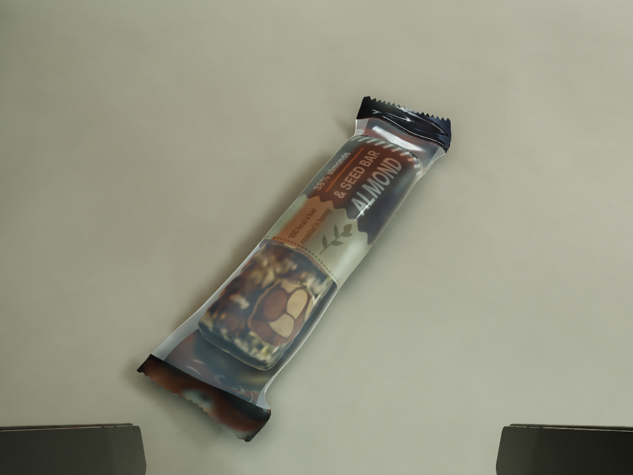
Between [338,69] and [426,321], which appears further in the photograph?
[338,69]

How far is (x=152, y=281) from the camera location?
219 mm

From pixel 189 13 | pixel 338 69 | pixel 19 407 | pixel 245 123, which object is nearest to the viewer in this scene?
pixel 19 407

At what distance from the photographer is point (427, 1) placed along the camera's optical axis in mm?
345

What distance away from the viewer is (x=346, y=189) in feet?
0.723

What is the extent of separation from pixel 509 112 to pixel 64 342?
0.223m

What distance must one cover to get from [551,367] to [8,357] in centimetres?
18.8

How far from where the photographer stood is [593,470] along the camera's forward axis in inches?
3.00

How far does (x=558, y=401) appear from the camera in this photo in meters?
0.192

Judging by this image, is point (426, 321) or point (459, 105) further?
point (459, 105)

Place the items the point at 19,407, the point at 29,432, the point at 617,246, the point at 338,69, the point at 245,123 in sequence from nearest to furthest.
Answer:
the point at 29,432
the point at 19,407
the point at 617,246
the point at 245,123
the point at 338,69

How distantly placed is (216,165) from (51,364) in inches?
4.21

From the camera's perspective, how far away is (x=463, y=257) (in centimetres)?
22.8

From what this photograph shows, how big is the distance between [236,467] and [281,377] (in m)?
0.032

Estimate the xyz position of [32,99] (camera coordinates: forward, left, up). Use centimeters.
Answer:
(28.5, 14.0, 6.8)

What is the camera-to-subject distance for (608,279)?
22.3cm

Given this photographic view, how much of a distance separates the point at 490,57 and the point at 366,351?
19.0cm

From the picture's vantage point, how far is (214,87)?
0.292 metres

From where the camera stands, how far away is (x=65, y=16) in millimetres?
331

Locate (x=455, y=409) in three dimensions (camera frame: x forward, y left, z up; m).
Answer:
(0.190, -0.046, -0.056)

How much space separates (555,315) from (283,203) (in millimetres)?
115

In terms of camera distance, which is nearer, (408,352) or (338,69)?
(408,352)

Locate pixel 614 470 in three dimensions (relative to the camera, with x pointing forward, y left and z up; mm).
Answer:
(71, -37, -29)
